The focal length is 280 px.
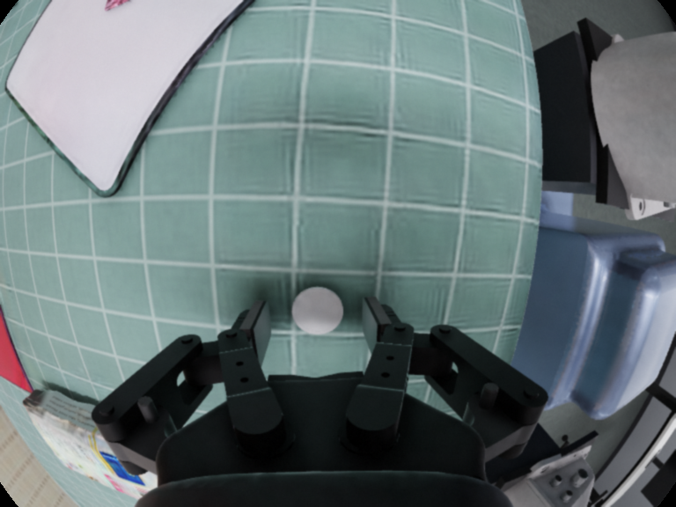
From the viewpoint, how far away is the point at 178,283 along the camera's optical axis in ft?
0.489

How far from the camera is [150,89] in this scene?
0.118 metres

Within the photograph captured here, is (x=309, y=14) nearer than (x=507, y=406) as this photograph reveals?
No

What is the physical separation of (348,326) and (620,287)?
0.317 meters

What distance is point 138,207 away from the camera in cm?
13.7

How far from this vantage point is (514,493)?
217 mm

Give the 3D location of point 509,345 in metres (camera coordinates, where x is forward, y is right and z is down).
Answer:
(0.177, 0.129, 0.069)

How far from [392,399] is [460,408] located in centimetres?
4.6

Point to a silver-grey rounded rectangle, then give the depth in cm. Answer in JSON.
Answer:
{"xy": [107, 100], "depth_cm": 11.5}

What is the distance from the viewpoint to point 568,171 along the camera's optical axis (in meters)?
0.180

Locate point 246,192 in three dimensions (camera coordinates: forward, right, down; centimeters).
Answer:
(14.1, -4.8, -3.2)

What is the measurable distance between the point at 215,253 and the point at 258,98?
0.089m

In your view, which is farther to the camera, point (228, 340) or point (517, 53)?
point (517, 53)

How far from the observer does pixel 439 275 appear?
0.522ft

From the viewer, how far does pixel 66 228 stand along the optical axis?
134 millimetres

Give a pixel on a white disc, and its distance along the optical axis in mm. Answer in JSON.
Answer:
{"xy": [326, 305], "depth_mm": 154}

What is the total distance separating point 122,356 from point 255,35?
23.3cm

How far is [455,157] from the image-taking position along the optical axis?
14.4cm

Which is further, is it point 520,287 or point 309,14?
point 520,287
